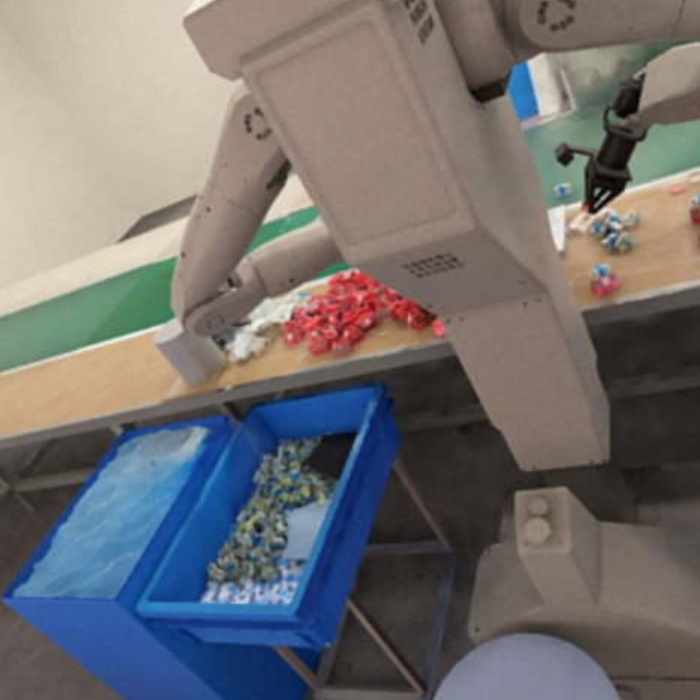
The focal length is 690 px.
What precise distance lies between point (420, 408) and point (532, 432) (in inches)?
51.36

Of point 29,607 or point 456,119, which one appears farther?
point 29,607

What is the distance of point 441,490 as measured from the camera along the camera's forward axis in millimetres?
2172

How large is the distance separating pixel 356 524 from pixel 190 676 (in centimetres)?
52.4

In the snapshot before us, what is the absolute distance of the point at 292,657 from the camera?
1712mm

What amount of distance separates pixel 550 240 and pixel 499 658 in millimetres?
703

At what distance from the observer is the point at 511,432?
4.106 ft

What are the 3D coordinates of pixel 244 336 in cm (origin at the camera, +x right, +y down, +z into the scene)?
(-27.5, -3.5, 182.0)

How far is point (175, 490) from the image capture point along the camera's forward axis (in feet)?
5.373

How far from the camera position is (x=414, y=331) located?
1523 mm

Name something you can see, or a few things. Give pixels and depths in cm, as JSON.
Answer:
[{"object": "crate", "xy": [295, 601], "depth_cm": 123.0}]

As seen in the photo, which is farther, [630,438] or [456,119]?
[630,438]

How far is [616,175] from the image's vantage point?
1.255 meters

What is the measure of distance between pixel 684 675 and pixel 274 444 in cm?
106.5

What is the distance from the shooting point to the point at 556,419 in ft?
3.937

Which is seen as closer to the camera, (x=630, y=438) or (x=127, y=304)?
(x=630, y=438)

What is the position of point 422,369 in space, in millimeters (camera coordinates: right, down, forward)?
(284, 77, 2724)

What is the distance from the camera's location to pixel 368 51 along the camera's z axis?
0.717 m
